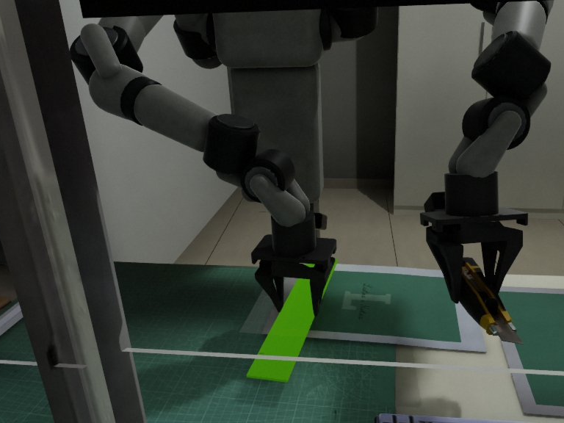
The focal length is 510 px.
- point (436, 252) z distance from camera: 22.8in
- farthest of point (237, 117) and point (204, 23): point (204, 23)
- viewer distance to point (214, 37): 37.1in
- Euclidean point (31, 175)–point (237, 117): 15.5in
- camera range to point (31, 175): 10.4in
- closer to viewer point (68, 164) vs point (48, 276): point (68, 164)
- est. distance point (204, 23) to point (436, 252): 25.0in
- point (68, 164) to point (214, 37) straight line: 30.3in
